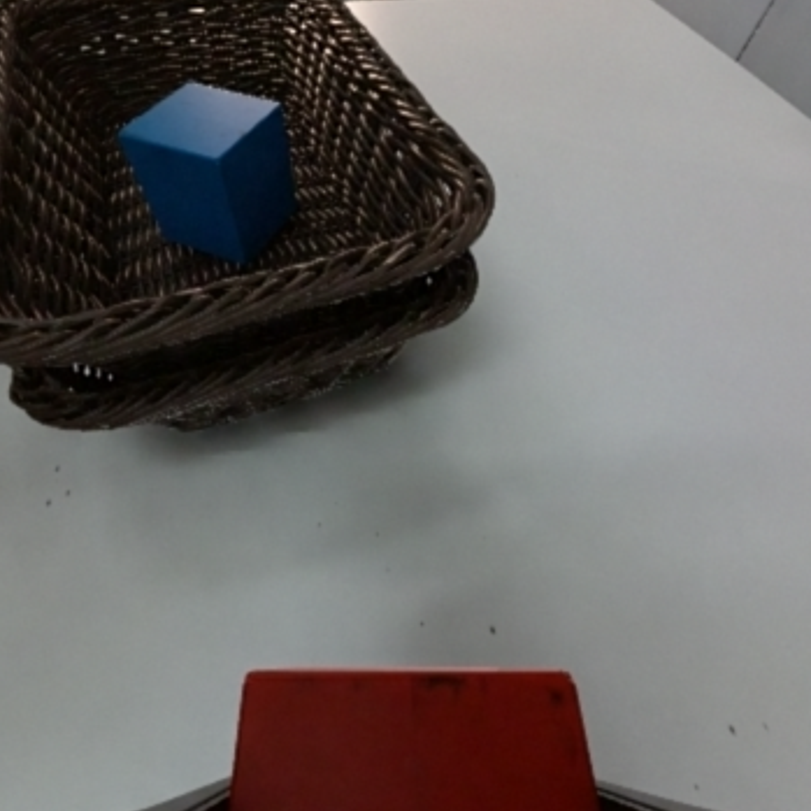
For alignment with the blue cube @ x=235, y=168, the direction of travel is left.
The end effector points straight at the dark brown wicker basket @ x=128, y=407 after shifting 0.090 meters to the left and 0.060 meters up.
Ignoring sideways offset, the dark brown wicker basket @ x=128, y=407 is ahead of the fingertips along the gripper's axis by 0.086 meters.
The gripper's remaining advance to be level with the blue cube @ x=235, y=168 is 0.126 meters.
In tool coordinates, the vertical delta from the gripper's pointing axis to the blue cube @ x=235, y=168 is 0.154 meters up.
